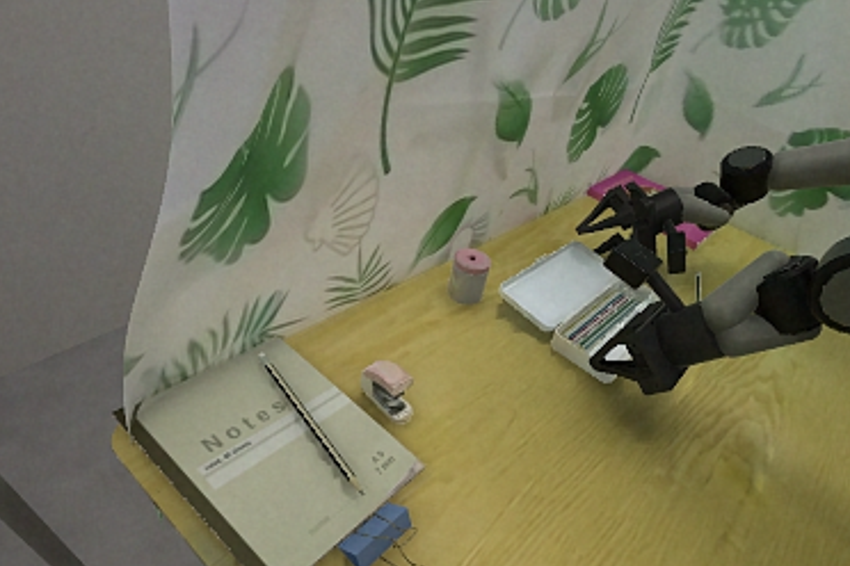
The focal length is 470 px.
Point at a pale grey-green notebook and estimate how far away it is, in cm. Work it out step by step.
Pixel: (227, 443)
Edges: (198, 514), (340, 390)
Apparent span = √((340 − 198)² + (514 − 390)²) = 189 px
Real span ≈ 15.5 cm
Depth = focal length × real span / apparent span = 470 × 15.5 / 189 = 38.5 cm
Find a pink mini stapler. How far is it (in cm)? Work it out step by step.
Pixel: (382, 377)
Edges: (370, 365), (413, 411)
Apparent span = √((413 − 370)² + (411 − 365)²) = 63 px
Real span ≈ 6.2 cm
Depth = focal length × real span / apparent span = 470 × 6.2 / 63 = 46.3 cm
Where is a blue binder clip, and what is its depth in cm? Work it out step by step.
Pixel: (362, 551)
Edges: (352, 561), (408, 512)
Apparent span = √((408 − 352)² + (561 − 512)²) = 74 px
Real span ≈ 5.4 cm
Depth = focal length × real span / apparent span = 470 × 5.4 / 74 = 34.3 cm
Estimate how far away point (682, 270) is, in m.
0.628
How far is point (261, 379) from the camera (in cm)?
45.1
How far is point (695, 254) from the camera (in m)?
0.832
